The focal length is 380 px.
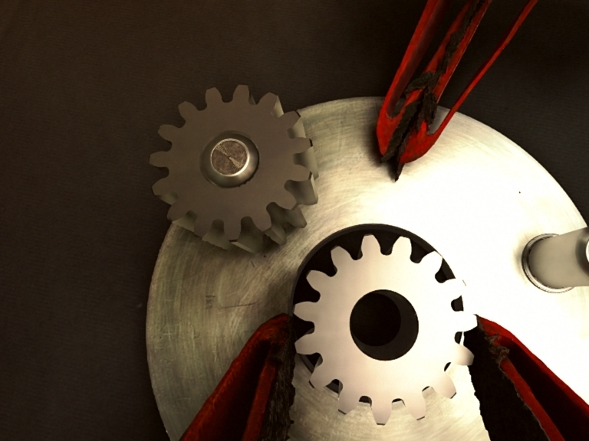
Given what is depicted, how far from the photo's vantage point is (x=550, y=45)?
12.7 centimetres

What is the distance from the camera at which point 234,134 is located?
0.10 meters

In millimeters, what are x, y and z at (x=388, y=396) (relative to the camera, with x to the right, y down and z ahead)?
(21, 39, 81)

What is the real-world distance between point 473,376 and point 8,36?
0.20 m

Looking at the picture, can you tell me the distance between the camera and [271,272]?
116mm

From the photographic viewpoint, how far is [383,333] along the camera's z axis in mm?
116

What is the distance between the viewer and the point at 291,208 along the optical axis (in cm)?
9.3

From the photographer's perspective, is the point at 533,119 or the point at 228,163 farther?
the point at 533,119

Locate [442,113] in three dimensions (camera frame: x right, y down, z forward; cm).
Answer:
(4.8, -3.5, 11.9)

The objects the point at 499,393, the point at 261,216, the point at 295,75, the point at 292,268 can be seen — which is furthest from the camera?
the point at 295,75

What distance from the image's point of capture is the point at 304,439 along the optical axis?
10.5 cm

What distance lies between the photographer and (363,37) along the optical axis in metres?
0.14

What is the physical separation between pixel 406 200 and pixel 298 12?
3.30 inches

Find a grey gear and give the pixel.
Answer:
(271, 133)

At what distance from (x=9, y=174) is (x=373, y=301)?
0.14 metres

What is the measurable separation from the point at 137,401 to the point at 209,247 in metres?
0.05

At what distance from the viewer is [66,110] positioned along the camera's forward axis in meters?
0.15

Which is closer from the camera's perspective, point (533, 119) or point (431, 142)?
point (431, 142)
